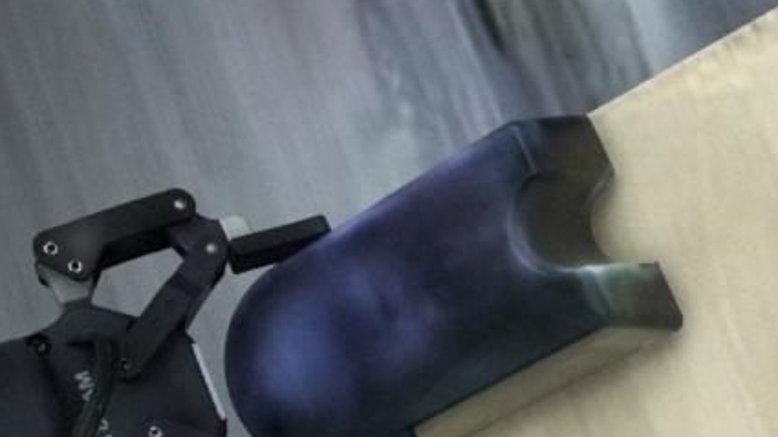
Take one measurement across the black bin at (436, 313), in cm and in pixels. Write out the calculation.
True size ≈ 15.8 cm
Opposite edges: (234, 409), (590, 227)
Size in pixels = √((590 - 234)² + (409 - 227)²) = 400 px
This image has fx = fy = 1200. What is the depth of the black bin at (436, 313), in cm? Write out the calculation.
Distance = focal length × true size / size in pixels = 1200 × 15.8 / 400 = 47.4 cm
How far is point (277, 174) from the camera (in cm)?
155.9
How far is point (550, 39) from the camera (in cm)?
139.5
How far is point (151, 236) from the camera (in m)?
0.443
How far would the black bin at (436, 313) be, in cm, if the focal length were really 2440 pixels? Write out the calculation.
Distance = focal length × true size / size in pixels = 2440 × 15.8 / 400 = 96.4 cm
